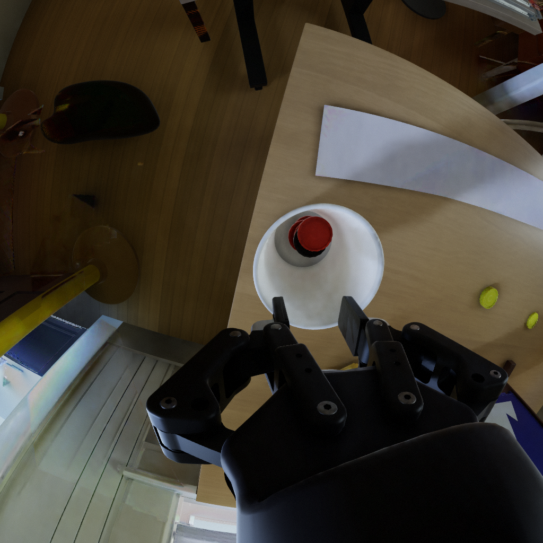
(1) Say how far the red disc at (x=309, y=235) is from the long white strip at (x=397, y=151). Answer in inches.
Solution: ~5.6 inches.
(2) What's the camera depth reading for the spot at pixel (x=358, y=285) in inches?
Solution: ~8.3 inches.
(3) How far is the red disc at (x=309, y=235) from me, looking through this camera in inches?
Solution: ~9.7 inches.
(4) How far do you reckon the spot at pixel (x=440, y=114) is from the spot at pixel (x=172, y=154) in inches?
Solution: ~36.3 inches.
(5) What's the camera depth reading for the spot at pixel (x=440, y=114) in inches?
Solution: ~9.5 inches.
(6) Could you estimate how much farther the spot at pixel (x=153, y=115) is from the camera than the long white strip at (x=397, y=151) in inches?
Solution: ~20.0 inches.
